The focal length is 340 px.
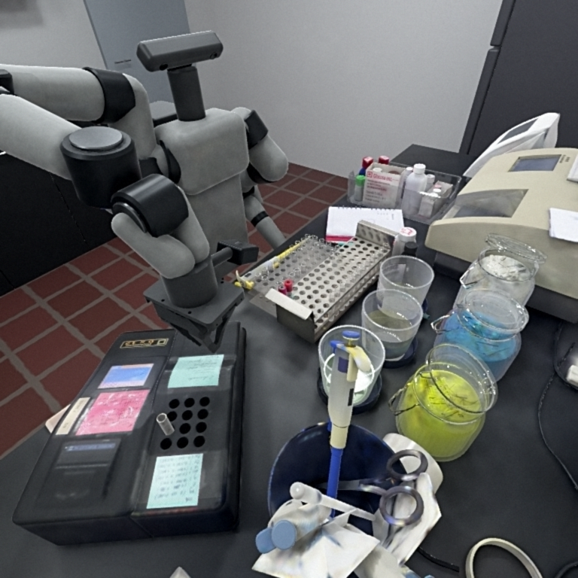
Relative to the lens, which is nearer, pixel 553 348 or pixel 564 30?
pixel 553 348

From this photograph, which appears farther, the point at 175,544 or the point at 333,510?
the point at 175,544

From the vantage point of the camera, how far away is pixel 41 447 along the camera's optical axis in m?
0.535

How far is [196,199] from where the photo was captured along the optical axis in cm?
78.4

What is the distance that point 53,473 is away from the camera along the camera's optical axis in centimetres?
40.7

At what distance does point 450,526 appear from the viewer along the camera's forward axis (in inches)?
17.28

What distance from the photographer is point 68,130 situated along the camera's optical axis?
1.097 feet

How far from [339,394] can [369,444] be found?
8.0cm

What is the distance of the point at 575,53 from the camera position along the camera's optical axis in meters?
1.456

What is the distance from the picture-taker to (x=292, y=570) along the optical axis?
264 millimetres

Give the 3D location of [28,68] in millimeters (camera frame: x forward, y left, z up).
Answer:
(502, 378, 321)

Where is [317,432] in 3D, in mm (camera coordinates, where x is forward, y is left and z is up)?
(413, -34, -172)

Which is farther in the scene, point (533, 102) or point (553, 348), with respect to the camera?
point (533, 102)

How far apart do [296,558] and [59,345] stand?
2.040 meters

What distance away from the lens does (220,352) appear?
558 mm

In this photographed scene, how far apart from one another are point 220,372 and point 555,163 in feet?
2.941

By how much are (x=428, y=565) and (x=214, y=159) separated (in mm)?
766
